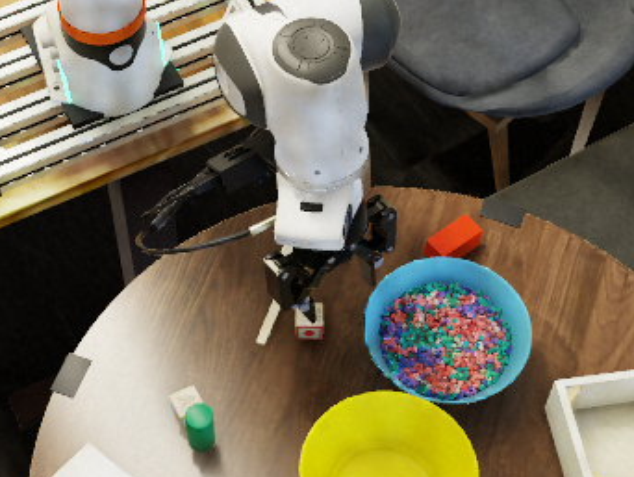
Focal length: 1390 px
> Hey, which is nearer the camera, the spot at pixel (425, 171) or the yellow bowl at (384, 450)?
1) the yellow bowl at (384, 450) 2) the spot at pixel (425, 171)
1
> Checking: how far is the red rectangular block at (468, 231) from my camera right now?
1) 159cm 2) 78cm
1
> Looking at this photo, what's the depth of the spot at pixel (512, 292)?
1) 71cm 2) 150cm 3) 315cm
2
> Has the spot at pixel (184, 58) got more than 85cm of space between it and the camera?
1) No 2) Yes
2
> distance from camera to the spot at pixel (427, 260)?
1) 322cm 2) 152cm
2
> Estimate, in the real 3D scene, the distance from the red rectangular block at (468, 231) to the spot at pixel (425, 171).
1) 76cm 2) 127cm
2
